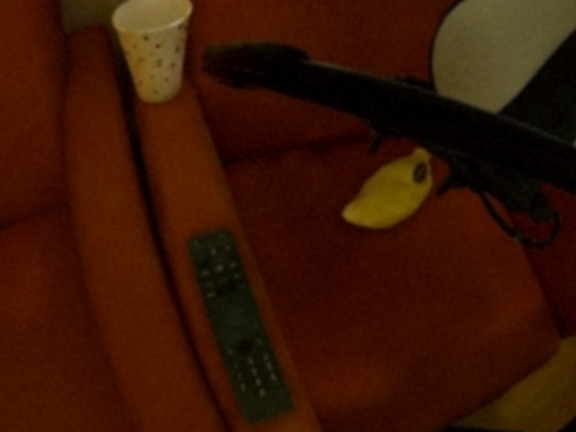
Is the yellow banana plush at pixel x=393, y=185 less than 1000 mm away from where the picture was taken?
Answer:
Yes
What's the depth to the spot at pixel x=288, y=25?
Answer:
Roughly 499 mm from the viewpoint.
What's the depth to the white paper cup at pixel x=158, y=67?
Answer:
Close to 428 mm.
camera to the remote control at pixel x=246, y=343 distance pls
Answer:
336 mm, roughly.
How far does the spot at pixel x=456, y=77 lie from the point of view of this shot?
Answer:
Roughly 169 mm.
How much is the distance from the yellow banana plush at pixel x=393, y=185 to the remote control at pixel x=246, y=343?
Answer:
412 mm
